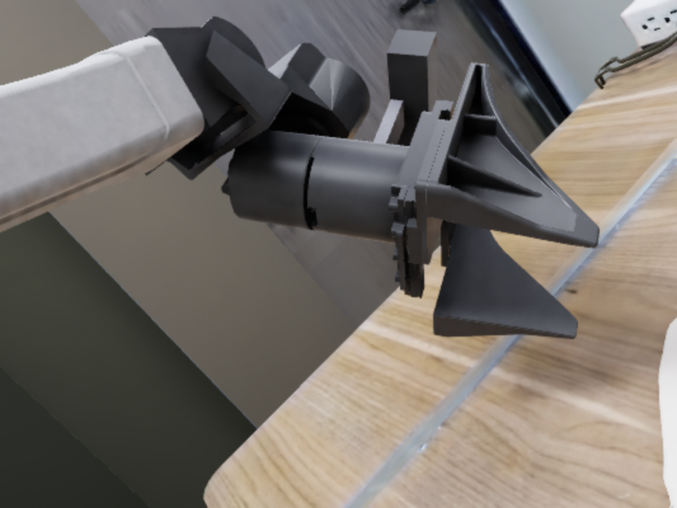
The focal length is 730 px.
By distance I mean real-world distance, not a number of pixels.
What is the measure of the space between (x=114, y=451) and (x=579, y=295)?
1485 millimetres

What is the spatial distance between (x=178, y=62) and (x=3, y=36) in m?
1.414

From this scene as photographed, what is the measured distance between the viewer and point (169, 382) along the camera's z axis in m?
1.787

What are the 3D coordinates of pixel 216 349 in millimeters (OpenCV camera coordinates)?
(-300, 236, 1782)

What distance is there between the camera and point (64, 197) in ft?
1.075

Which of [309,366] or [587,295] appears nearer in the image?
[587,295]

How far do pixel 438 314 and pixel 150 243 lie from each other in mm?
1388

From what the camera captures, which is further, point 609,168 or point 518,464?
point 609,168

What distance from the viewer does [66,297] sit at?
1.686 m

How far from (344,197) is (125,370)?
57.86 inches

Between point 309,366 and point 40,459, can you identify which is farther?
point 309,366

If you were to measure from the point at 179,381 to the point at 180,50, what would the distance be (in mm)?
1514

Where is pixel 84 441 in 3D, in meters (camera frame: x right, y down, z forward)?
(-0.602, 0.444, 1.714)

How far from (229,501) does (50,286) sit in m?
1.211

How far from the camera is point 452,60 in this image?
2.012 metres

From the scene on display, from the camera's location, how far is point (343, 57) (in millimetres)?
1885

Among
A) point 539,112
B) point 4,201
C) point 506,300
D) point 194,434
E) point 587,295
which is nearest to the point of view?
point 4,201

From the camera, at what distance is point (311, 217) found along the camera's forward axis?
1.420 feet

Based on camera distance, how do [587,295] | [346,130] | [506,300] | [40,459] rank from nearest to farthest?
1. [506,300]
2. [346,130]
3. [587,295]
4. [40,459]

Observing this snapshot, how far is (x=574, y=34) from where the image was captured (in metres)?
1.998

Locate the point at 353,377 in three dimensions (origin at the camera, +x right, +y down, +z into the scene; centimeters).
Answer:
(1.3, 10.9, 64.3)

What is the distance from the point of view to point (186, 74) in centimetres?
37.2

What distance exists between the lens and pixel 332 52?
187.2 centimetres
